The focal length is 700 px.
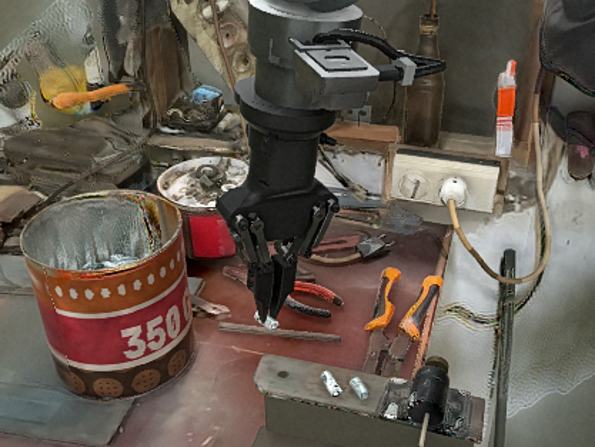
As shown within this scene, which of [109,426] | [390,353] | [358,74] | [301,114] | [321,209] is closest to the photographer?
[358,74]

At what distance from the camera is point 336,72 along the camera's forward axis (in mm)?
417

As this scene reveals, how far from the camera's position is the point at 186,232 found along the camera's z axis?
0.908 m

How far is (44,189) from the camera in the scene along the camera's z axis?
41.93 inches

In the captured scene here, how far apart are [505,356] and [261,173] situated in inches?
25.87

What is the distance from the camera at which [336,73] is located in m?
0.415

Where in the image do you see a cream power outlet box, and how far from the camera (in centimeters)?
(418,170), 90.9 centimeters

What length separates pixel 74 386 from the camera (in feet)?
2.370

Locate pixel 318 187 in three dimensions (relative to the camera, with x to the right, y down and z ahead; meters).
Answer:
(0.017, -0.027, 0.537)

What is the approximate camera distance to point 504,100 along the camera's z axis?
3.045 ft

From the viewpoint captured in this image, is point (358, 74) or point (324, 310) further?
point (324, 310)

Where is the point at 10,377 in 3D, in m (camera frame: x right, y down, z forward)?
(-0.293, 0.159, 0.752)

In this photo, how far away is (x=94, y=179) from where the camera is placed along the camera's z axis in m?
1.021

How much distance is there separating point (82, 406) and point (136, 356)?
0.258ft

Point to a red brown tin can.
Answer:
(114, 360)

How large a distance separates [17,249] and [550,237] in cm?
70.1

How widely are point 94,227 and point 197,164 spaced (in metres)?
0.236

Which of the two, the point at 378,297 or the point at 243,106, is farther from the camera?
the point at 378,297

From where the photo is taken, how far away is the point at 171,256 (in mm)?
682
